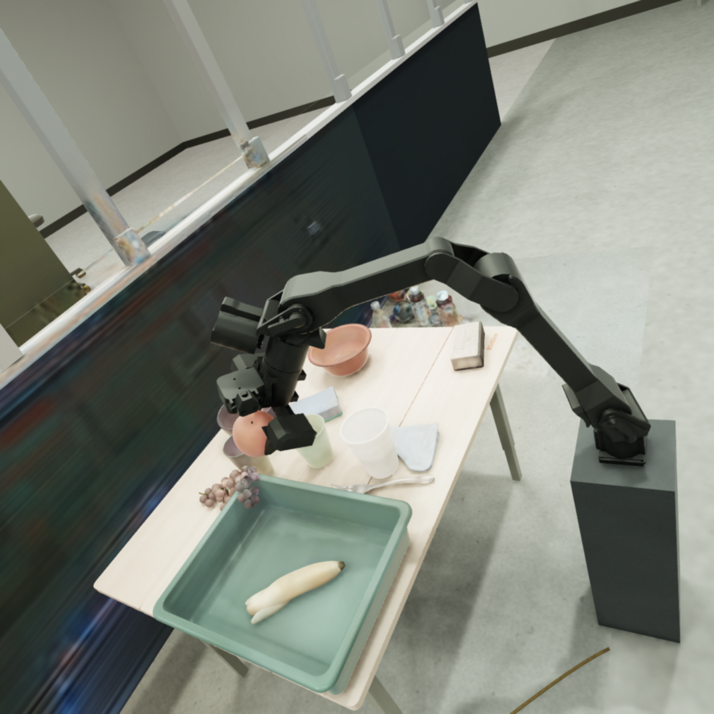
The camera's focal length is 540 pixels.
> Tell me the distance from the camera to the bottle located at x=448, y=313. No need to be exact.
79 inches
> Need depth of the white round cup located at x=372, y=443 from the camera. No need to be exact.
36 inches
> Give the 3D distance separating pixel x=397, y=288 and the grapes located at x=241, y=479. No need to be exact.
20 inches
> Where along the depth axis is the metal utensil located at x=418, y=479, counting from the camera? No need to be exact.
37 inches
> I want the one farther from the camera, the grapes located at x=241, y=479 or the half peeled banana located at x=302, y=584.
The grapes
> What's the distance between the half peeled banana located at x=302, y=584 and the white round cup located at x=372, y=443? No need to be exact.
10 inches
